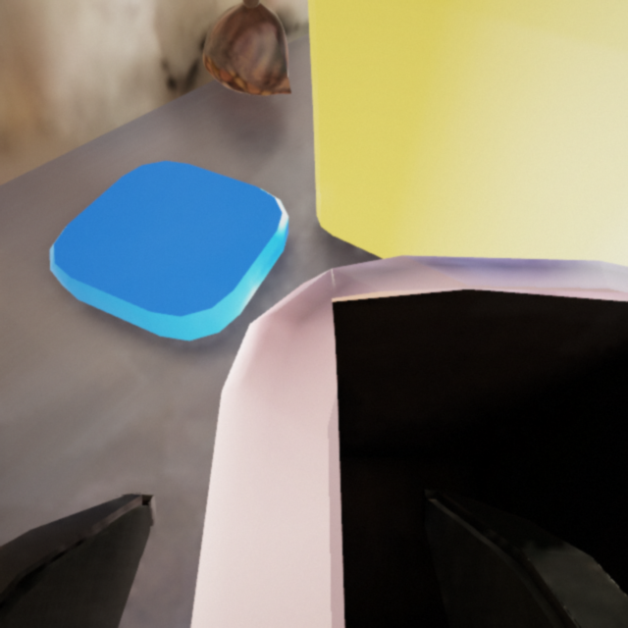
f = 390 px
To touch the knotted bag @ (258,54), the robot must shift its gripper 4 centimetres to the left, 18 centimetres up and 25 centimetres forward.
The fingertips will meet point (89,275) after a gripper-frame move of 11 centimetres to the left, 3 centimetres up and 14 centimetres forward.
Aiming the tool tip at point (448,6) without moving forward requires 5 centimetres to the right and 12 centimetres up.
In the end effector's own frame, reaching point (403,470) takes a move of 4 centimetres to the right, 5 centimetres down and 8 centimetres forward.
